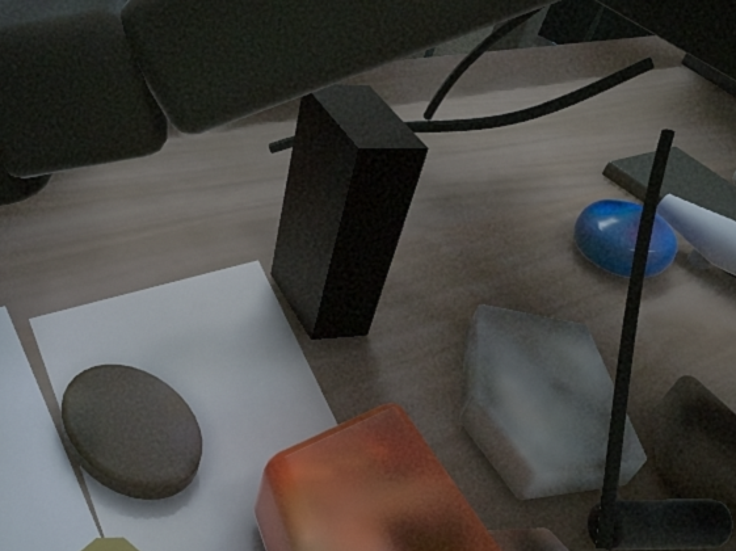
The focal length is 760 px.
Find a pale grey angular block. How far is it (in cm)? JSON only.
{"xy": [538, 383], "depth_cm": 40.2}
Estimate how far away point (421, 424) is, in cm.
40.1
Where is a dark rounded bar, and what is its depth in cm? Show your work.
Pixel: (705, 514)
Edge pixels: (672, 498), (672, 549)
Size in the image = 549 − 498 = 51 px
Real size ≈ 2.4 cm
Distance = focal length × real size ÷ size in the image = 760 × 2.4 ÷ 51 = 35.8 cm
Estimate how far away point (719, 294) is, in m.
0.537
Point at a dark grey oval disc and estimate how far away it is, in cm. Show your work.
Pixel: (105, 406)
Edge pixels: (63, 397), (199, 466)
Size in the image = √((199 − 63)² + (466 − 397)²) = 153 px
Real size ≈ 7.2 cm
Distance = focal length × real size ÷ size in the image = 760 × 7.2 ÷ 153 = 35.8 cm
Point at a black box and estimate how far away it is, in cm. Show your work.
Pixel: (323, 276)
Edge pixels: (327, 338), (371, 86)
Size in the image = √((371 − 327)² + (338 − 86)²) = 256 px
Real size ≈ 13.7 cm
Distance = focal length × real size ÷ size in the image = 760 × 13.7 ÷ 256 = 40.7 cm
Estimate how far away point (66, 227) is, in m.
0.457
